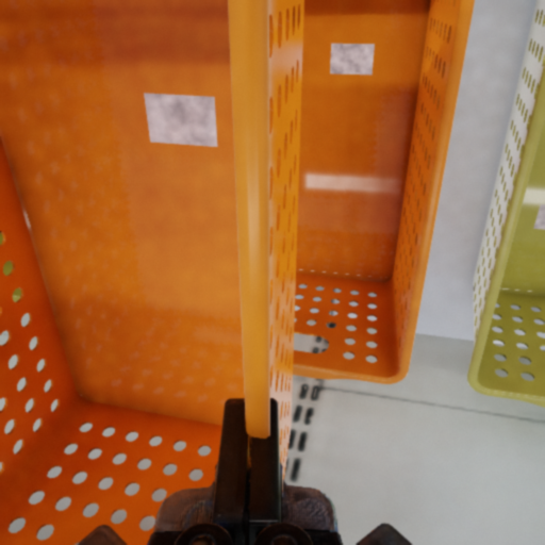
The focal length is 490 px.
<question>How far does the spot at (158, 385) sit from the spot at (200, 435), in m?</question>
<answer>0.039 m</answer>
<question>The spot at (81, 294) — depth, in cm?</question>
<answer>26.4 cm</answer>
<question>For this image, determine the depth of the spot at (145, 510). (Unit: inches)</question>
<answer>9.9 in</answer>
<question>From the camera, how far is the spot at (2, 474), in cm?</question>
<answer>25.7 cm</answer>
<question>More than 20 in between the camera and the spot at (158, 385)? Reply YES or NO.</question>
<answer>NO</answer>
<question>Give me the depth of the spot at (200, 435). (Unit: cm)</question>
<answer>28.7 cm</answer>
